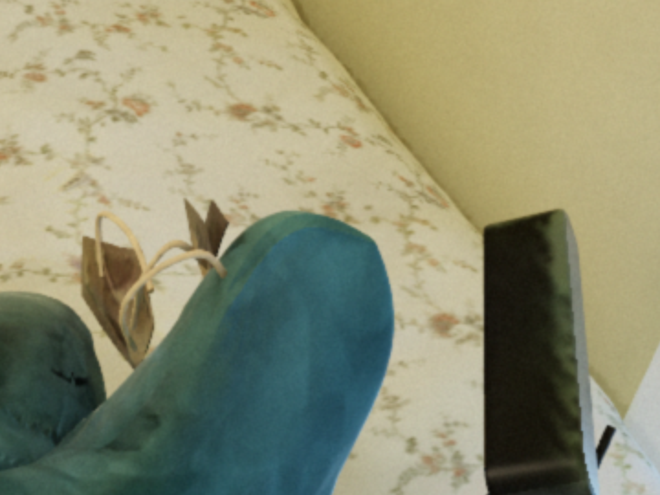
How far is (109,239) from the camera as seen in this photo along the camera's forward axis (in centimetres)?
139.1

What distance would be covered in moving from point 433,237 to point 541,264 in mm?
893

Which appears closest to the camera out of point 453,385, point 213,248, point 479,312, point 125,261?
point 213,248

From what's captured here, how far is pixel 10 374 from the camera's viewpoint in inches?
36.25

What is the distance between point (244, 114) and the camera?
5.198ft

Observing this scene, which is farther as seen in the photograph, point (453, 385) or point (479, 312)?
point (479, 312)

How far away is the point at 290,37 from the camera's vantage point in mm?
1718

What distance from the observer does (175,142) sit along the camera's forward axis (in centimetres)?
152.3

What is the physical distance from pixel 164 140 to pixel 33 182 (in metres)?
0.16

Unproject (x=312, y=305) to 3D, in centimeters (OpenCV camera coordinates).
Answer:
(-1.2, 3.9, 91.3)

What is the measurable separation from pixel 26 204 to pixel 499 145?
56.2 centimetres

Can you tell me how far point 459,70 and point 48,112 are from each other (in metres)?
0.49

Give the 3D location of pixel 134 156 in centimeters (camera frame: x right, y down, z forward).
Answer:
(-21.3, -9.9, 149.1)

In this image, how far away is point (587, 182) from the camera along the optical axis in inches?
59.04

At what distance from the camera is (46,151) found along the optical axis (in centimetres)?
147.0

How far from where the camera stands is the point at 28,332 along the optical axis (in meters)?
0.96

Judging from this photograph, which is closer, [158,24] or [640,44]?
[640,44]
